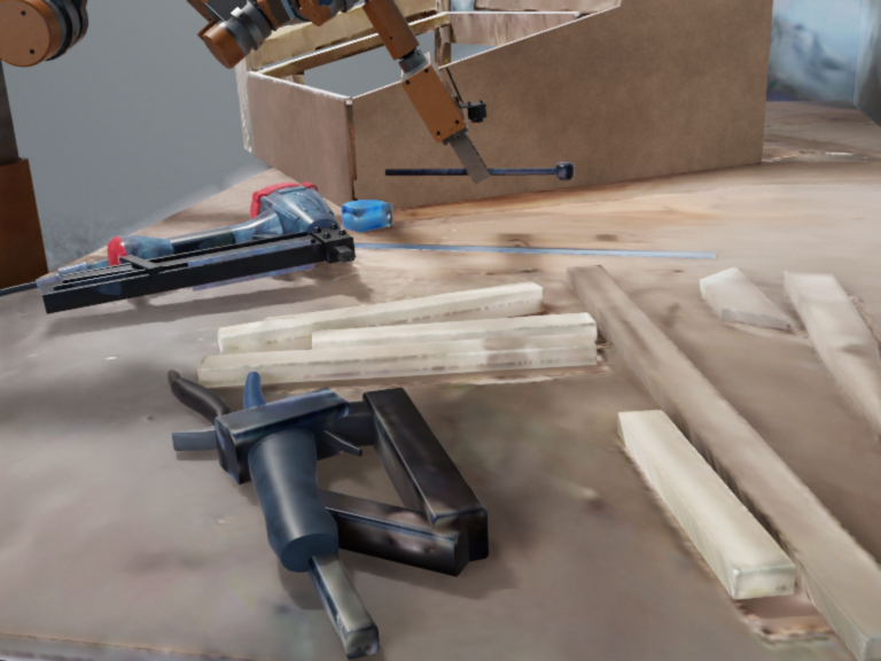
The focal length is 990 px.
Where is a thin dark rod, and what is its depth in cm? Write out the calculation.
Position in the image: (562, 169)
Opposite edges: (488, 171), (574, 171)
Size in the image = 574 - 488 = 86 px
Physical size ~ 11.5 cm
Distance from the camera = focal length * physical size / size in the image = 990 * 11.5 / 86 = 132.4 cm
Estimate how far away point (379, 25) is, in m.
1.245
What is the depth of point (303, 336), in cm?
94.7
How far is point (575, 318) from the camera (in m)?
0.951
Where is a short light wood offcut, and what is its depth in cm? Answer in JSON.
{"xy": [716, 504], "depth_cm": 60.5}
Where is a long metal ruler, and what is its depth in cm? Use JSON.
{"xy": [600, 250], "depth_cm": 125.2}
